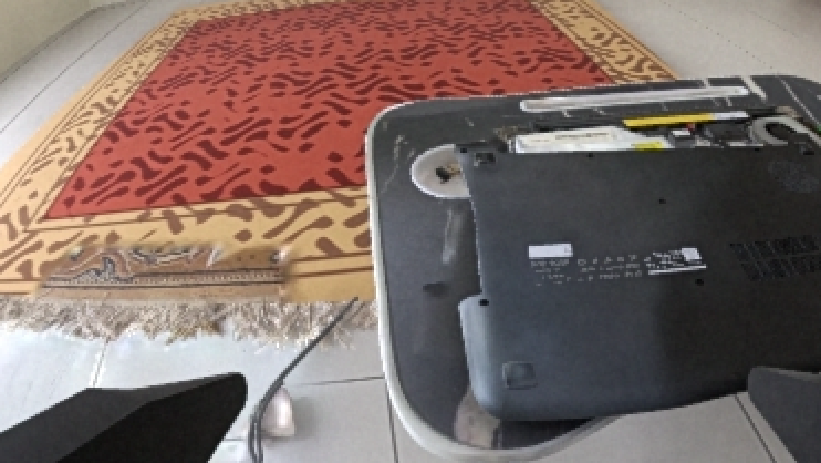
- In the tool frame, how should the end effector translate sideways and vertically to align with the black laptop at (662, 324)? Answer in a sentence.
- To center the black laptop at (662, 324) on the tool axis, the gripper moves 3.9 in right and 1.7 in down.
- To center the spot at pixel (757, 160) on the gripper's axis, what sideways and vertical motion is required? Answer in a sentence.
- The move is 9.3 in right and 2.2 in up.
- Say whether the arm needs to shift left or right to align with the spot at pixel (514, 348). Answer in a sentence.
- For the spot at pixel (514, 348), it's right.
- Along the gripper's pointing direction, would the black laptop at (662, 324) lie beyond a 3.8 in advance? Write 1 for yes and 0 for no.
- 1
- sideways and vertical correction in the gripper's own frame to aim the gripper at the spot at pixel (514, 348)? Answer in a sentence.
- To center the spot at pixel (514, 348) on the tool axis, the gripper moves 0.5 in right and 1.9 in down.
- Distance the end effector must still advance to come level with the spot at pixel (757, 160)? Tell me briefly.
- Looks like 12.1 in.
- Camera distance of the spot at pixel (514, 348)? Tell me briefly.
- 10.5 in or so.
